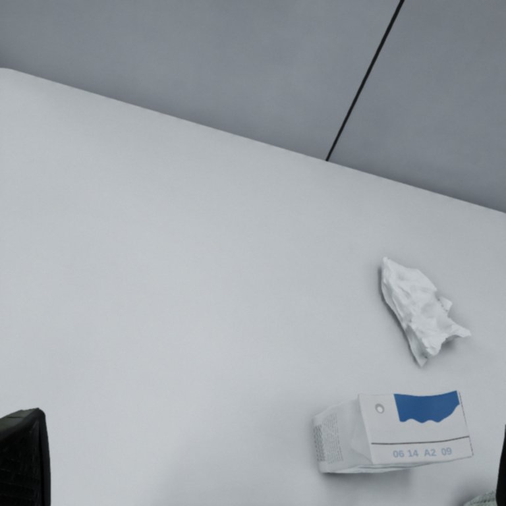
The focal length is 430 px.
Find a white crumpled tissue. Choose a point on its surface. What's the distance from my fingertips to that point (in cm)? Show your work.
Where the fingertips would meet: pixel (275, 451), depth ~ 8.3 cm
White crumpled tissue: pixel (397, 284), depth ~ 37.9 cm
Forward = object depth - fingertip depth = 37.9 - 8.3 = 29.6 cm
Right of the fingertips ~ 12.3 cm
Down from the fingertips ~ -1.1 cm
Straight-line distance = sqrt(forward**2 + right**2 + down**2) = sqrt(29.6**2 + 12.3**2 + (-1.1)**2) = 32.1 cm
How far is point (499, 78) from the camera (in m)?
0.344
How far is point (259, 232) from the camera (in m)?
0.415
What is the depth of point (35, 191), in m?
0.403
